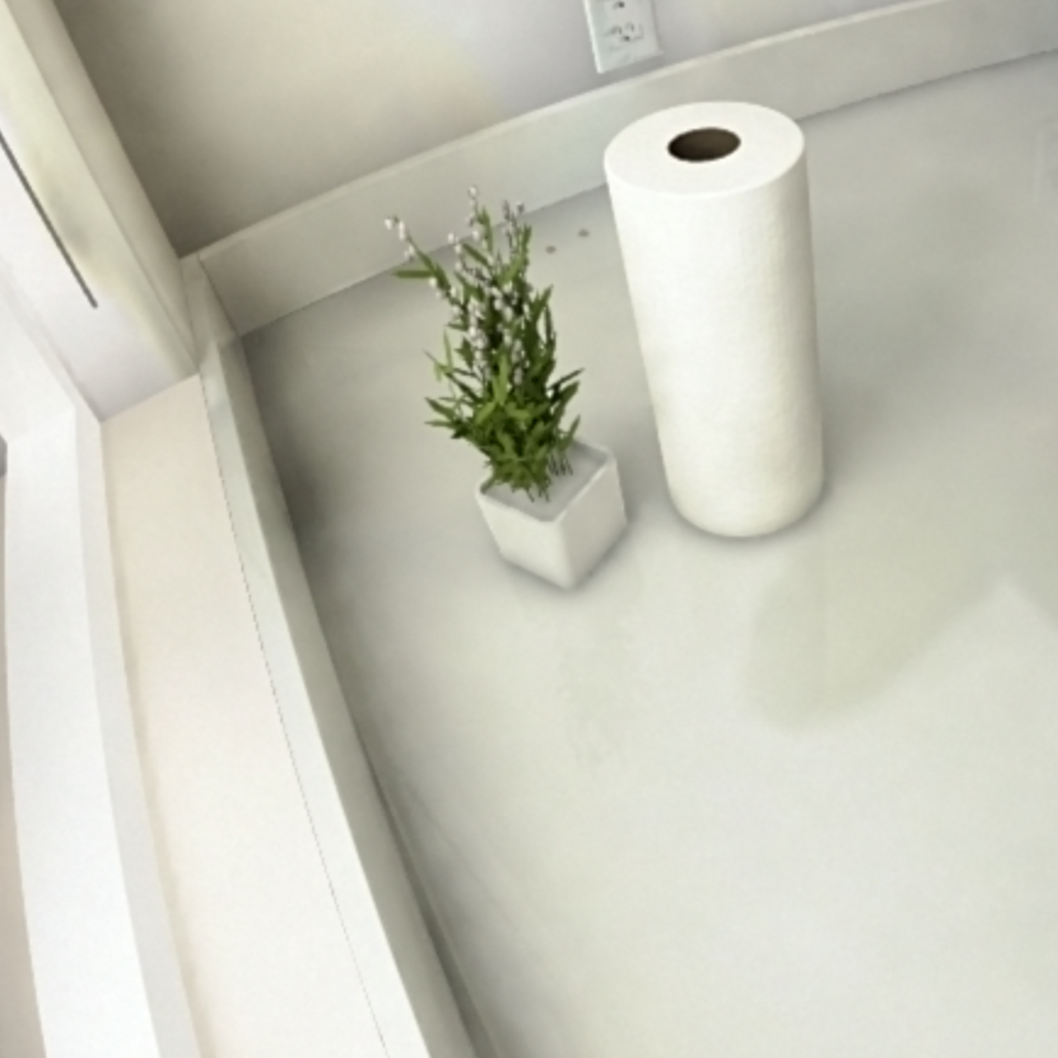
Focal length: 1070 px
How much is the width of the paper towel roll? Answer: 11.1 centimetres
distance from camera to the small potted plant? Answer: 71.0 centimetres
